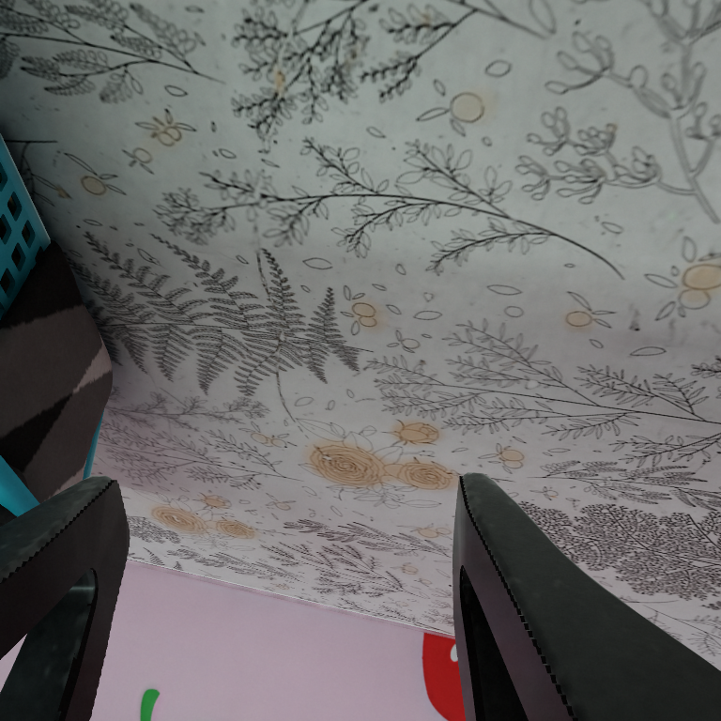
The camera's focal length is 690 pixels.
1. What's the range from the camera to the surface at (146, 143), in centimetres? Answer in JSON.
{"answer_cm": 22.2}
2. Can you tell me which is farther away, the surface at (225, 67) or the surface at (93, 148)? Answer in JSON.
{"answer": "surface at (93, 148)"}
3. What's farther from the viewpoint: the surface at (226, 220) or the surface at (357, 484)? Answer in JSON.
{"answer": "surface at (357, 484)"}
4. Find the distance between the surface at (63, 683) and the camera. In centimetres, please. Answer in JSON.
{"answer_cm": 8.7}
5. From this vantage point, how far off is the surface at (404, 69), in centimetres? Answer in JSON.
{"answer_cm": 18.3}
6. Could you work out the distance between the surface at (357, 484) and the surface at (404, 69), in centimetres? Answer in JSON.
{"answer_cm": 24.1}
